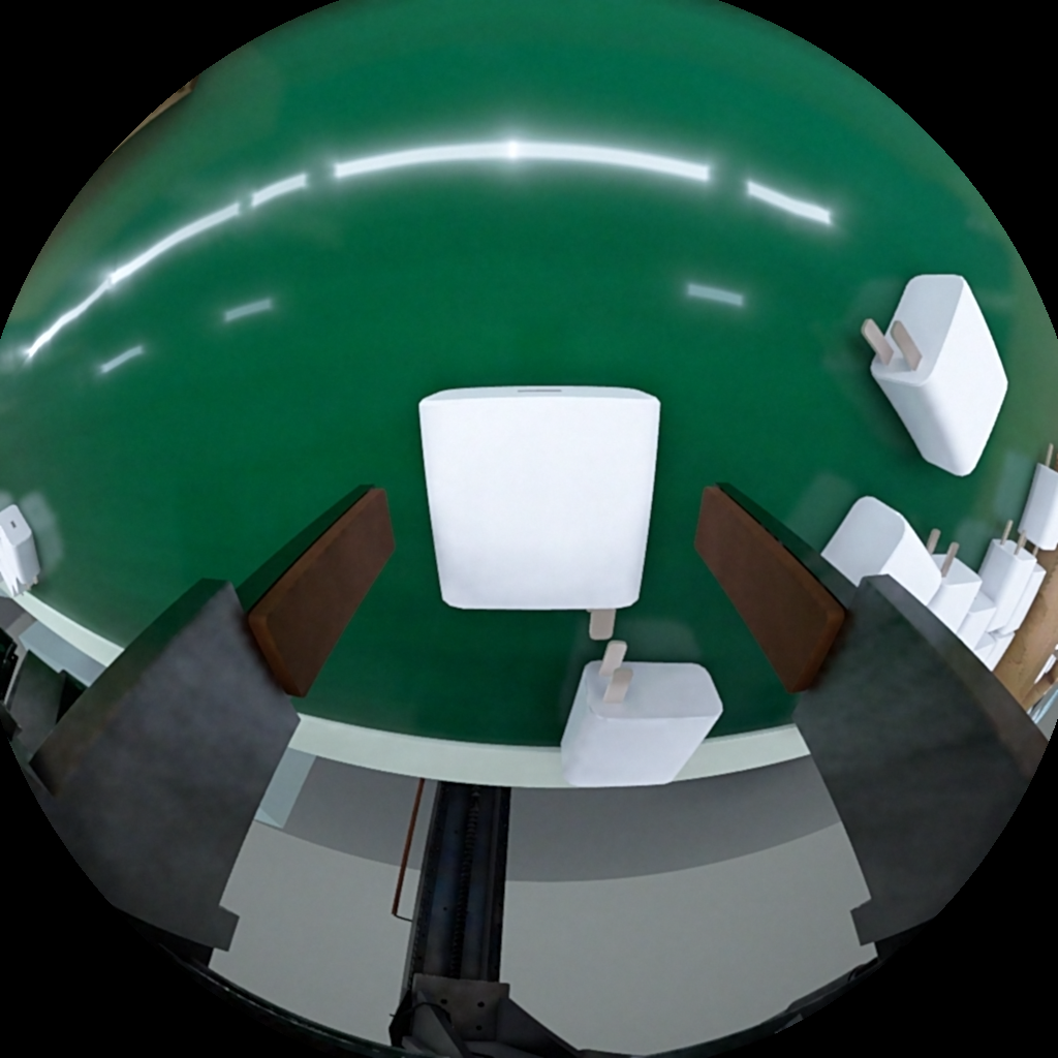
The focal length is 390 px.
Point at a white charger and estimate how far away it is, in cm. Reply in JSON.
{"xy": [530, 522], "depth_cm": 8.2}
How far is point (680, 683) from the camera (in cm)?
12.7
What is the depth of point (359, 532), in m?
0.07
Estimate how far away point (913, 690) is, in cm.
2.3
